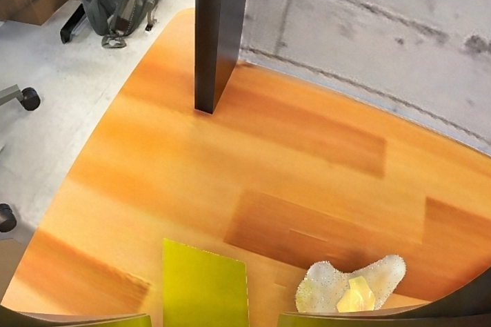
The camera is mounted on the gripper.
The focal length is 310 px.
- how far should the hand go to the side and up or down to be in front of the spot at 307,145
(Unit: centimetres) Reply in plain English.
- Just 5.3 centimeters right and 4.0 centimeters up.
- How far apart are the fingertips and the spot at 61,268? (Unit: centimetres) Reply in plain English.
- That's about 8.1 centimeters.
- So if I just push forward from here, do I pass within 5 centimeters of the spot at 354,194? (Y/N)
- N
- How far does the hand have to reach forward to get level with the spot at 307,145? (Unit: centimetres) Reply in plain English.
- 8.6 centimeters along the approach axis.
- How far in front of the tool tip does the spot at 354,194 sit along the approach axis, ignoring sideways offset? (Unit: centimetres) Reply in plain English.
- 6.6 centimeters.
